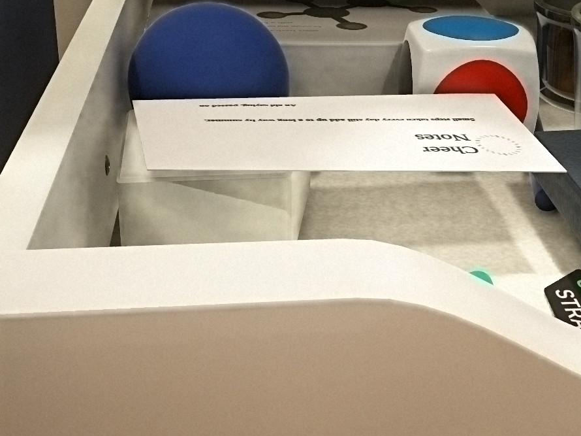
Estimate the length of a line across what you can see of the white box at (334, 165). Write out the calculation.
Physical size ≈ 13.8 cm
Endpoints: (117, 173), (554, 158)
Size in pixels = √((554 - 117)² + (173 - 158)²) = 437 px
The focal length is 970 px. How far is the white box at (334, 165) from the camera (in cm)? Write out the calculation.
Depth = focal length · physical size / size in pixels = 970 · 13.8 / 437 = 30.6 cm
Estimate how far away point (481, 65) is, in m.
0.380
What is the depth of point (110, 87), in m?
0.338
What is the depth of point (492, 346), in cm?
12.6
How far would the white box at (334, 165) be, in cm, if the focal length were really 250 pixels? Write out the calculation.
Depth = focal length · physical size / size in pixels = 250 · 13.8 / 437 = 7.9 cm
